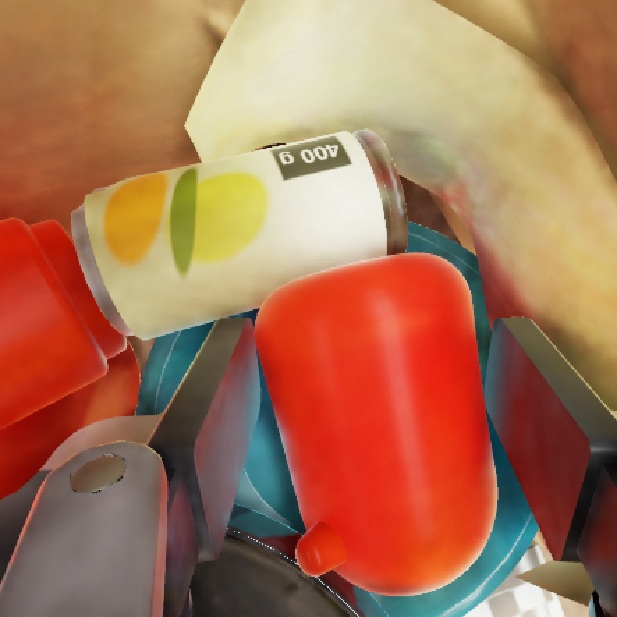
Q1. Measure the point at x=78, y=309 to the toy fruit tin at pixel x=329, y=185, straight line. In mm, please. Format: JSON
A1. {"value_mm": 51}

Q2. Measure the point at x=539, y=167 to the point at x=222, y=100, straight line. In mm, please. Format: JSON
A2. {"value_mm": 57}

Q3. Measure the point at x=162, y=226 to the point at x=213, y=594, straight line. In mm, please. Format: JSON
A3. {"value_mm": 76}

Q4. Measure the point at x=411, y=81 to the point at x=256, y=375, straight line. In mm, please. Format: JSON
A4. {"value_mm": 63}

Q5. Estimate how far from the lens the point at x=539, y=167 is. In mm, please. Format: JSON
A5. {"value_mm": 70}

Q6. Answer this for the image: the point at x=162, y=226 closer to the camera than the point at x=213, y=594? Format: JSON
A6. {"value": true}

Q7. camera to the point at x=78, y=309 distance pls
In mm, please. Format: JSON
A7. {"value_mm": 86}

